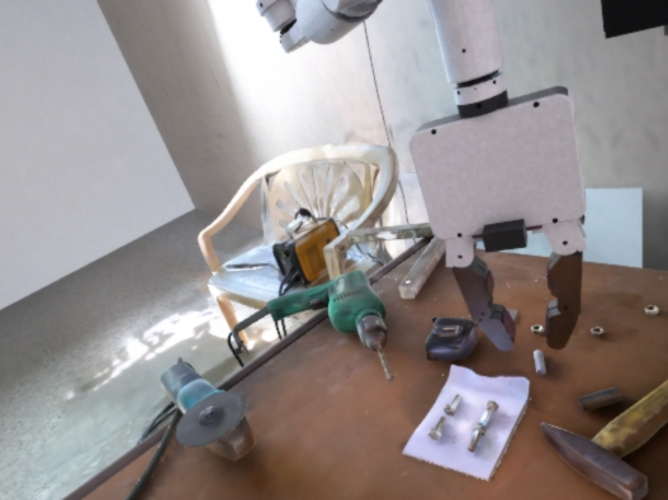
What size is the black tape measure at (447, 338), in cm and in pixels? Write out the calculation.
True size ~ 7.1 cm
Opposite edges: (427, 338), (478, 338)
Apparent size = 478 - 427 = 51 px
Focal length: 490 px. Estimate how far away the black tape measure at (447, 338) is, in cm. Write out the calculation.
Depth = focal length * true size / apparent size = 490 * 7.1 / 51 = 68.2 cm
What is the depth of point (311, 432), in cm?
65.8
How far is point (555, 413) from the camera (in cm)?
54.7
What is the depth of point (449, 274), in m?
0.90
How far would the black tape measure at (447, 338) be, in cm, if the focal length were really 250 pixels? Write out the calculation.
Depth = focal length * true size / apparent size = 250 * 7.1 / 51 = 34.8 cm
